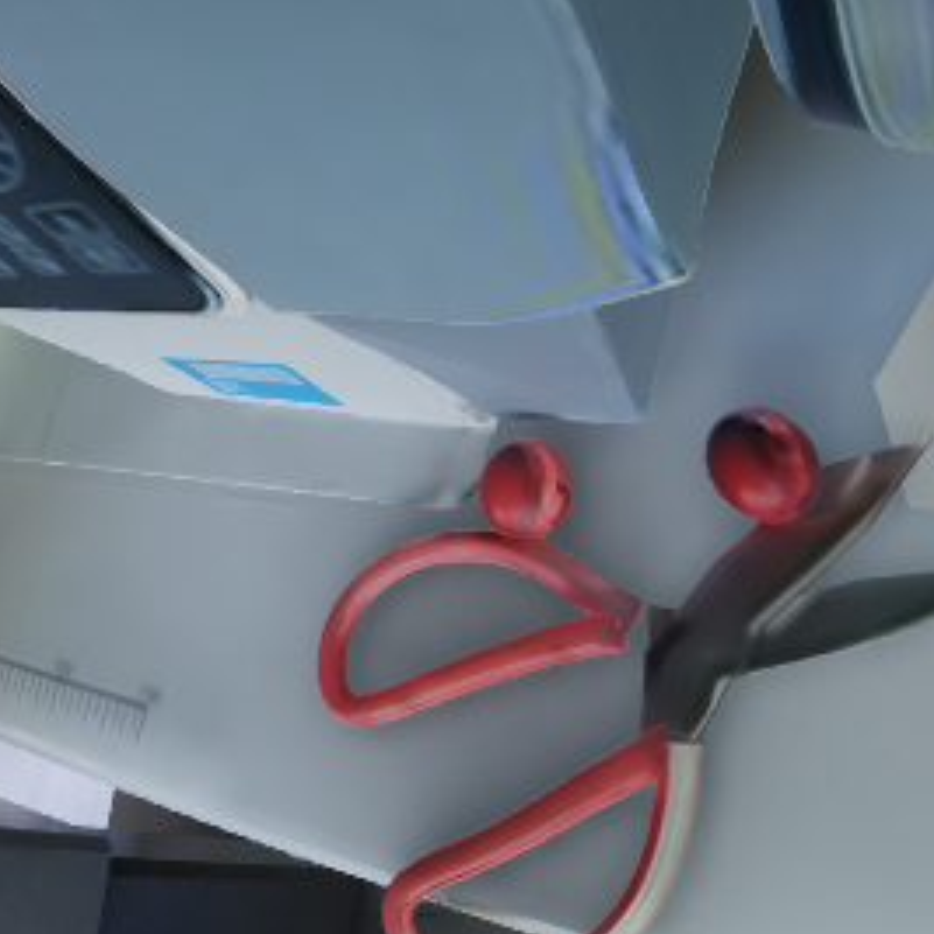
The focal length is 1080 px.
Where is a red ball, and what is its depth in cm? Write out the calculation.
Position in the image: (778, 467)
Edge pixels: (726, 499), (799, 427)
Apparent size = √((799 - 726)² + (499 - 427)²) = 103 px
Actual size ≈ 2.6 cm
Depth = focal length × actual size / apparent size = 1080 × 2.6 / 103 = 27.3 cm
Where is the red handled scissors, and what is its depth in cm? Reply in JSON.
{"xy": [757, 620], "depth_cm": 26.8}
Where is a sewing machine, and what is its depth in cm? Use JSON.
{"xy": [54, 75], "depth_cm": 15.5}
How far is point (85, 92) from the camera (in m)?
0.159
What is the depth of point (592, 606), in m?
0.285
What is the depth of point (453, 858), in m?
0.285
